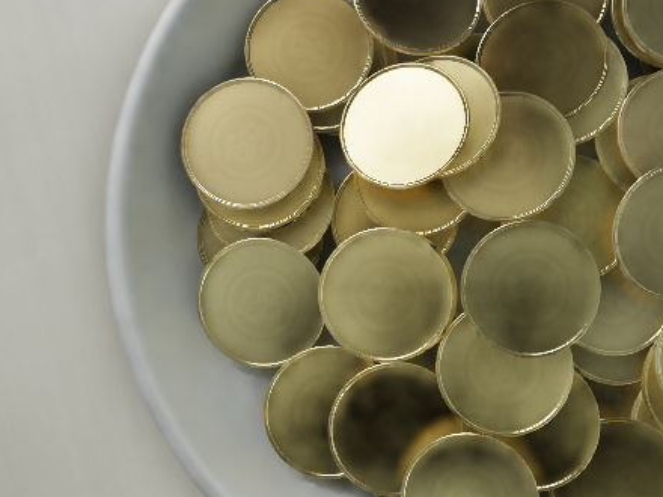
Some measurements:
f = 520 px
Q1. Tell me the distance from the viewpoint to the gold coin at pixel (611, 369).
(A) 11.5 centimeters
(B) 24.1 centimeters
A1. (A)

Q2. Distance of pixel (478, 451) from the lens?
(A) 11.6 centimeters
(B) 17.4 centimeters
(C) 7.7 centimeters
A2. (A)

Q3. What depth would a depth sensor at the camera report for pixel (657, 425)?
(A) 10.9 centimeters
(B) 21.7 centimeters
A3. (A)

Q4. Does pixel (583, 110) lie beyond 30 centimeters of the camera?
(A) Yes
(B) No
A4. (B)

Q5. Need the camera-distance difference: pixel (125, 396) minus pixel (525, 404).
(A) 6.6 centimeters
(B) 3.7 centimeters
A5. (B)

